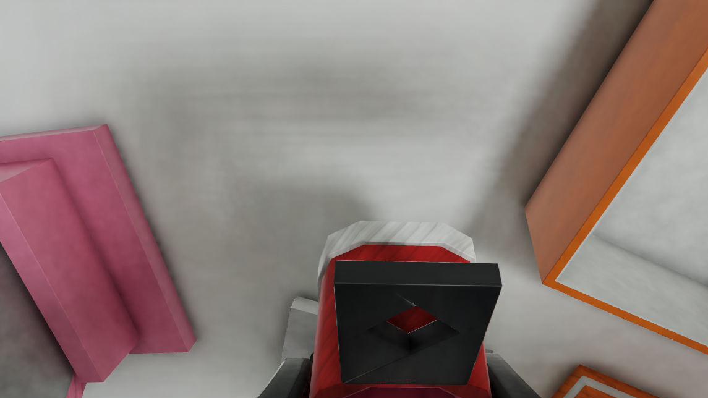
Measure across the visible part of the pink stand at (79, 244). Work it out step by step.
Real size ≈ 9.3 cm
Edges: (32, 132), (125, 355)
Size in the image = √((125 - 32)² + (355 - 132)²) = 242 px
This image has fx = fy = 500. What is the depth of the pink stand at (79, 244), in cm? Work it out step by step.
Distance from the camera = focal length · real size / size in the image = 500 · 9.3 / 242 = 19.2 cm
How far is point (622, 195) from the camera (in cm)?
16.2
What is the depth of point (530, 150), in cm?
16.4
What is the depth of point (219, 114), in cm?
17.2
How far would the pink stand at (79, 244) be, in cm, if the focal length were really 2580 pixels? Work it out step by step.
Distance from the camera = focal length · real size / size in the image = 2580 · 9.3 / 242 = 99.1 cm
